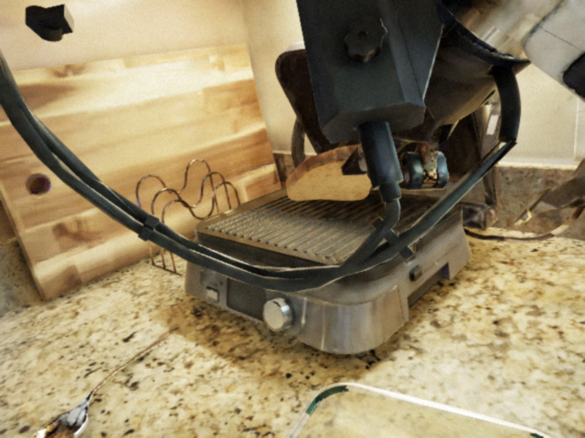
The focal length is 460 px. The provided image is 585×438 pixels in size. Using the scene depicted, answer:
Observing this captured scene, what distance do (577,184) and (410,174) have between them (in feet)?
0.960

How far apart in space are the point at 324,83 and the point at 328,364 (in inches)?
12.86

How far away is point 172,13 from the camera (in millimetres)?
795

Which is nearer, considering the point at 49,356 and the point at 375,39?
the point at 375,39

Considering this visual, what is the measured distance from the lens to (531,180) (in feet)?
2.027

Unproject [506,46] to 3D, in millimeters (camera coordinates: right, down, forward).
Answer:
(93, -75, 199)

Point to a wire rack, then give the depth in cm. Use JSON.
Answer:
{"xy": [152, 206], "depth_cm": 67.3}

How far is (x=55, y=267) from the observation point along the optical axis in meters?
0.661

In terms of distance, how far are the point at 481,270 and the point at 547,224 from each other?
140 mm

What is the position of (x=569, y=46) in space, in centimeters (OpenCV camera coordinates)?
(11.5, -7.1, 18.9)

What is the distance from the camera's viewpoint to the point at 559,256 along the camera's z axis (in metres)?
0.569

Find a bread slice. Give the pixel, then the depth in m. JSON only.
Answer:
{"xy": [315, 179], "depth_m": 0.390}

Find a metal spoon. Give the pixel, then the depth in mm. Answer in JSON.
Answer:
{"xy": [79, 422], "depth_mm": 410}

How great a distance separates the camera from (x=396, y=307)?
1.438 feet

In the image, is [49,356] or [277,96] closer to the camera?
[49,356]

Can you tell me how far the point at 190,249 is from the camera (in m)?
0.212

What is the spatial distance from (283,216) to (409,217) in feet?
0.518

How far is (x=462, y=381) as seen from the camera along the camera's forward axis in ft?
1.292

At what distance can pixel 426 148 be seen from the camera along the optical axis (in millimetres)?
275

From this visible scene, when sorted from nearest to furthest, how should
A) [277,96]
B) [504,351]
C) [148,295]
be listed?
[504,351]
[148,295]
[277,96]
